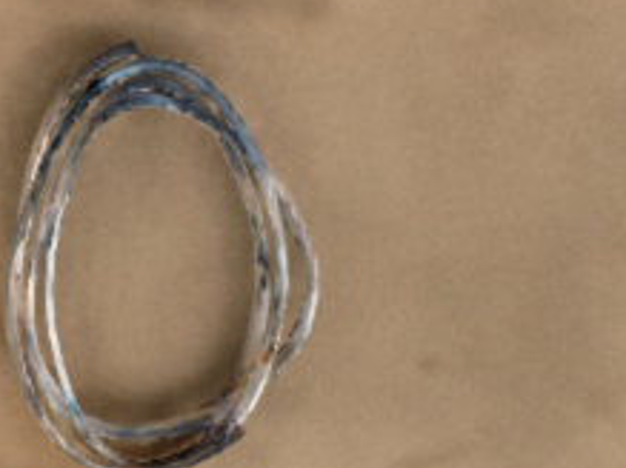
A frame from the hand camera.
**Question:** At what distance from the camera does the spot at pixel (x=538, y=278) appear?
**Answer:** 15.6 centimetres.

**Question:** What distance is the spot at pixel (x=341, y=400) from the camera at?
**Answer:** 16.0 centimetres.

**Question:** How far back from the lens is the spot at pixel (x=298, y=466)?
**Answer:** 16.3 centimetres.

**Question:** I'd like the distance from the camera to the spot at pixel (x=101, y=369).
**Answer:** 15.4 centimetres.

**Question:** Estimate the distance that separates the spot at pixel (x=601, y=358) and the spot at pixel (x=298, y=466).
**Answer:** 3.3 centimetres.

